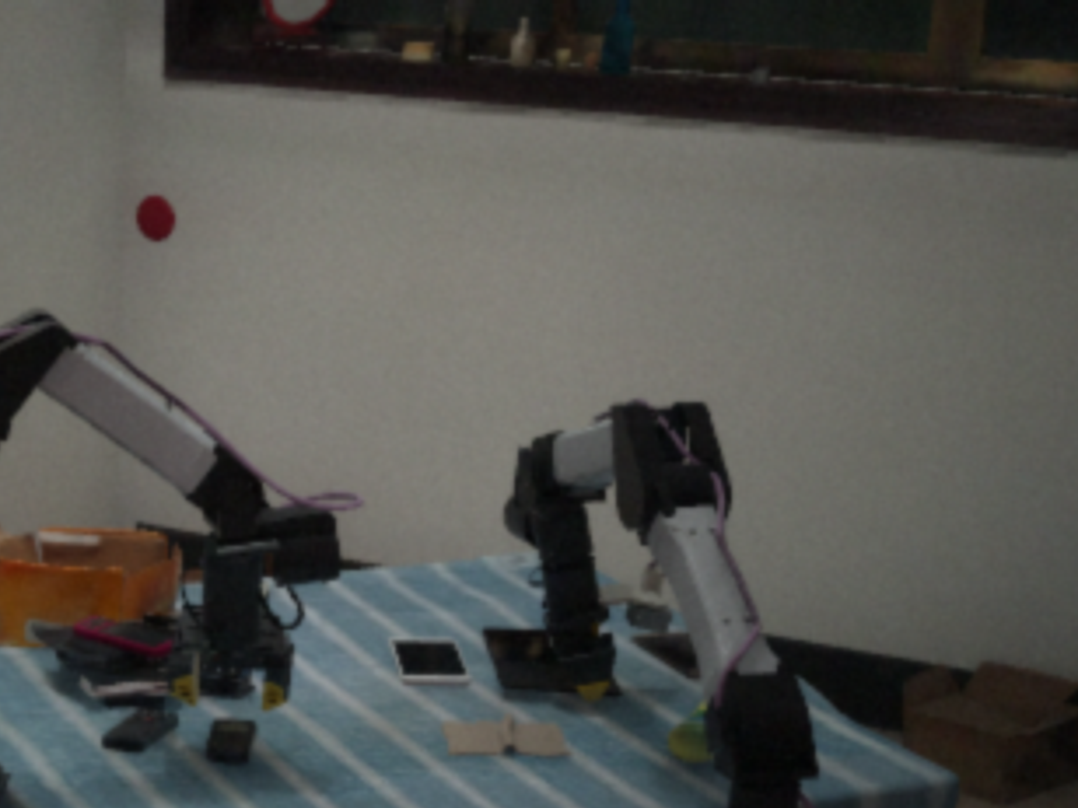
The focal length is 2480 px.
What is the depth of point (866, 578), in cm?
405.2
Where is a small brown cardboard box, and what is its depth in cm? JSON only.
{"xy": [1058, 746], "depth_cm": 381.2}
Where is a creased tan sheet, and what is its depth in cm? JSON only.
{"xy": [456, 732], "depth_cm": 252.1}
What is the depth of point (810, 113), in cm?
390.5
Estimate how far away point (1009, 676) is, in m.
3.919
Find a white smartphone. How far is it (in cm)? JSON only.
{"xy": [453, 669], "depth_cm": 270.3}
